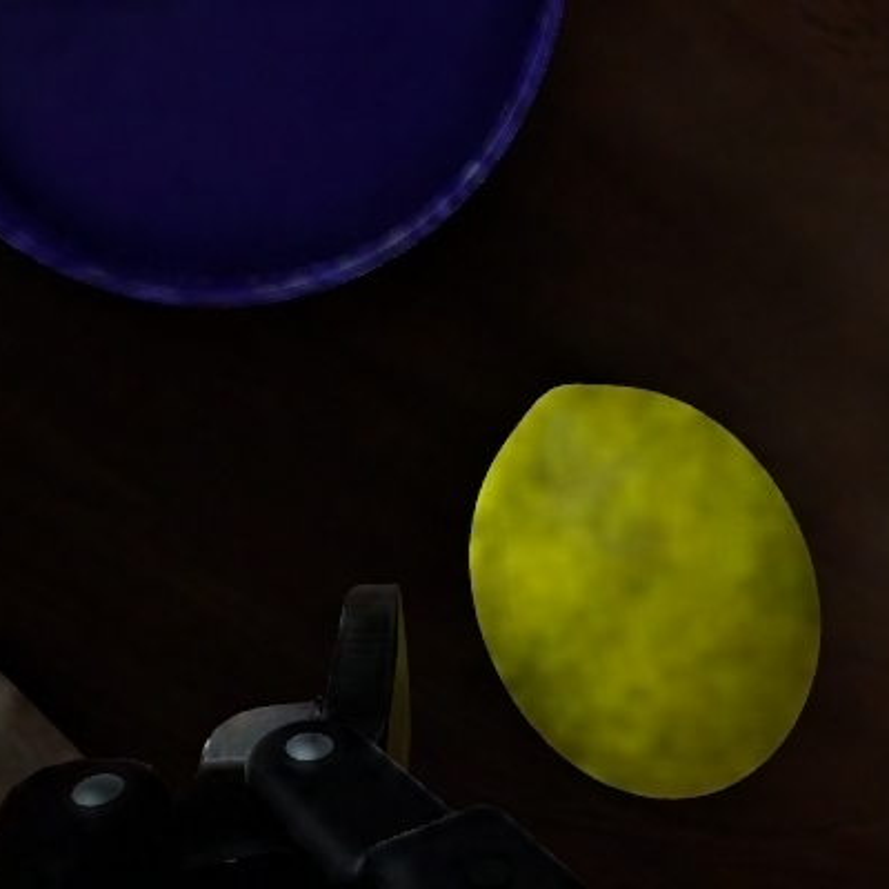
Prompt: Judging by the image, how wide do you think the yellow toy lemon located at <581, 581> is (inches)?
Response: 1.8 in.

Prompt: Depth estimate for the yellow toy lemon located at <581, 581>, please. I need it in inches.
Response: 6.1 in.

